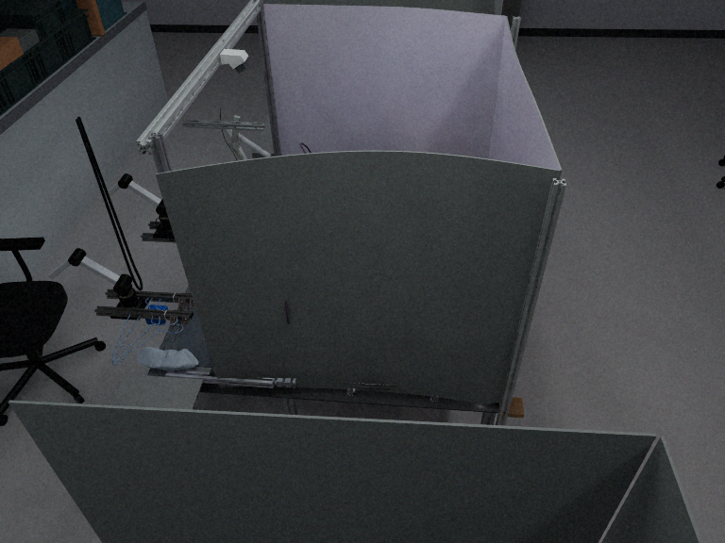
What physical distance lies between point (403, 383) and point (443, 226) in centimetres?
69.9

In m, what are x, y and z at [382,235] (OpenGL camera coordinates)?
(0.061, 0.110, -1.777)

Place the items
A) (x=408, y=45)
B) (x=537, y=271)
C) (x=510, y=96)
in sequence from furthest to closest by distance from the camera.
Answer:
(x=408, y=45) → (x=510, y=96) → (x=537, y=271)

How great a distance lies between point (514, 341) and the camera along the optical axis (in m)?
1.901

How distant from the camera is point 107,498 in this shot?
117.6 cm

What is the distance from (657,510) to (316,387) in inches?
57.06

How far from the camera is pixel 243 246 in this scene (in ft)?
5.892

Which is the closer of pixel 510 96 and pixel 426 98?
pixel 510 96

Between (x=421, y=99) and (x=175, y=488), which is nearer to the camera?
(x=175, y=488)

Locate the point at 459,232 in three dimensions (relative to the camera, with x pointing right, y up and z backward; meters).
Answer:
(0.283, 0.115, -1.722)

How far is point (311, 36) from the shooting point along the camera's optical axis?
100.81 inches

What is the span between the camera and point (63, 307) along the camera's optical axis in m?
2.950

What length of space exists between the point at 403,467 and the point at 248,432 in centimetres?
27.4

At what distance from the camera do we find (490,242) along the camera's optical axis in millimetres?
1712

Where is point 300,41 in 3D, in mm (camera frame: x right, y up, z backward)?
(-271, 1008, -2578)

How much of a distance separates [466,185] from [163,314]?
1.430 metres

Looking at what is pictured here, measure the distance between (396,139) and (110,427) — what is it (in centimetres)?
213.2

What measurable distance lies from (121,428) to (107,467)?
0.477ft

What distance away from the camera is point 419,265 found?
1822 mm

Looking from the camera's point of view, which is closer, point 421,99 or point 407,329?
point 407,329

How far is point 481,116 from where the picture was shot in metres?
2.704

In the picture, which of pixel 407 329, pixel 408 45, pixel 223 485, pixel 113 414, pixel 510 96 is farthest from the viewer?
pixel 408 45

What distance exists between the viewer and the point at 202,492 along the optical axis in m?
1.133
